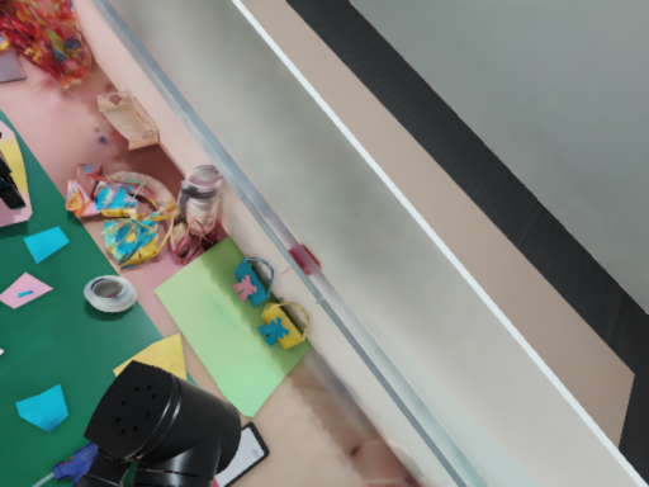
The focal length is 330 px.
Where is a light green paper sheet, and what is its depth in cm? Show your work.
Pixel: (251, 383)
Endpoints: (187, 263), (278, 384)
Size in the image = √((278 − 187)² + (384 − 263)²) = 151 px
Actual size ≈ 37.4 cm
Distance from the camera = focal length × actual size ÷ size in the image = 330 × 37.4 ÷ 151 = 81.7 cm
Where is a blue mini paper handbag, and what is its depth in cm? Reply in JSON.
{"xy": [251, 283], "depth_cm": 84.8}
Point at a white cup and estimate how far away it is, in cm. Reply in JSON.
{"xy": [100, 285], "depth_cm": 75.2}
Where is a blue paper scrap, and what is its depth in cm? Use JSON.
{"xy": [43, 249], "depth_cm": 74.3}
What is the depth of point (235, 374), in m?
0.78
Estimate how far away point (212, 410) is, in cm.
34.4
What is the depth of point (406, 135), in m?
1.37
